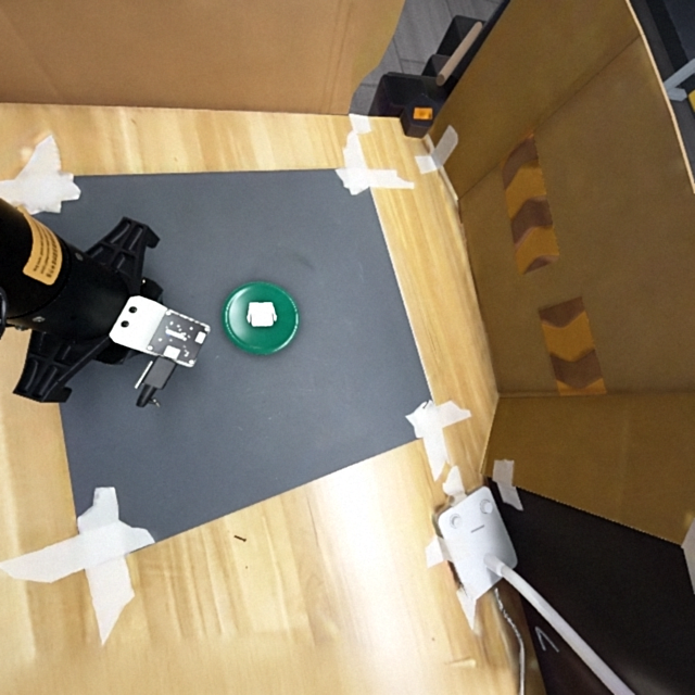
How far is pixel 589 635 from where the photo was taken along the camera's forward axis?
0.914ft

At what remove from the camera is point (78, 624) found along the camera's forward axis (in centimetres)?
24.3

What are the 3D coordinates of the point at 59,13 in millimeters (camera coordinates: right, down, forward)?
(-260, -301, 246)

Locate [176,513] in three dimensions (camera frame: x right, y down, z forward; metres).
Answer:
(-0.173, 0.167, 0.275)

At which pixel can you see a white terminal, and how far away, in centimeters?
(264,318), 31.3 centimeters

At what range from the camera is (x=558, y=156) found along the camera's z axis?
294 millimetres

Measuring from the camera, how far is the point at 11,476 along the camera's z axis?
24.7cm

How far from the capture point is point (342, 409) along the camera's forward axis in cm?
33.9

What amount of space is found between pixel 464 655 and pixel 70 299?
53.0 centimetres

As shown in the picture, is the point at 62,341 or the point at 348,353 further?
the point at 348,353

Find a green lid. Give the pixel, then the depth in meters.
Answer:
(237, 325), 0.315 meters

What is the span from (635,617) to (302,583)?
0.30 meters

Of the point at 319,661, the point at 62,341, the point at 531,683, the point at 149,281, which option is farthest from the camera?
the point at 531,683

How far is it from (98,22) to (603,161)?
0.49m

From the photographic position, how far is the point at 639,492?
0.736 ft

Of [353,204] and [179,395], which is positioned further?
[353,204]

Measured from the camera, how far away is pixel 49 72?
0.28 meters

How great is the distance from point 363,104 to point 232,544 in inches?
71.67

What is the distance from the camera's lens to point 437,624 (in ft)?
1.07
